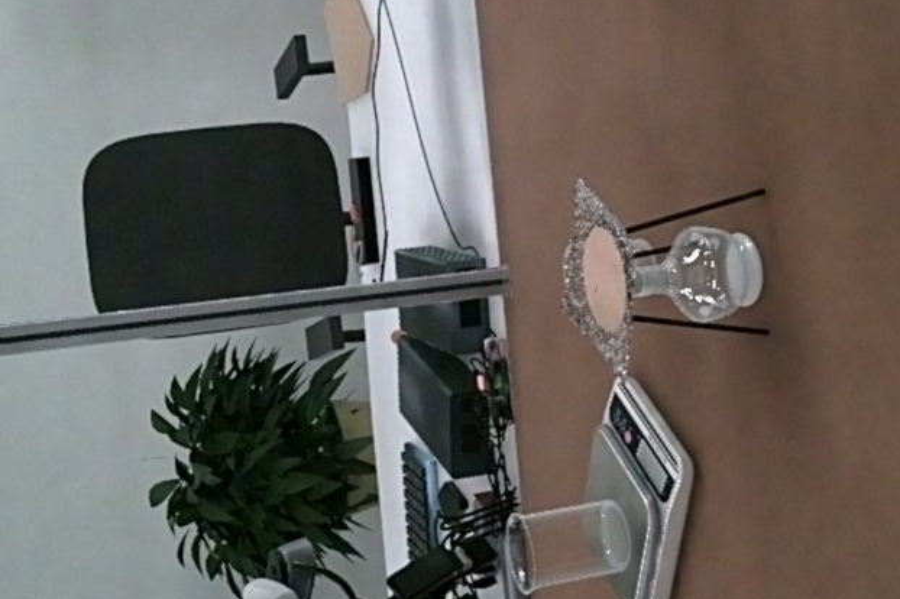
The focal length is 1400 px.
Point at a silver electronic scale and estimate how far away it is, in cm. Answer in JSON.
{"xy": [661, 473], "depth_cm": 125.8}
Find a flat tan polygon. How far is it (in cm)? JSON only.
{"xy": [361, 38], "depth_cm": 222.6}
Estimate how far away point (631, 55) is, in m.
1.301
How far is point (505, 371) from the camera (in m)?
1.704
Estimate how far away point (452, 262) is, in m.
1.737
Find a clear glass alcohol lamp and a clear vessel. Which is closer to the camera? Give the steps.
Clear glass alcohol lamp: pixel (690, 277), depth ~ 108.8 cm
Clear vessel: pixel (544, 554), depth ~ 126.3 cm
Depths: 108.8 < 126.3
Answer: clear glass alcohol lamp
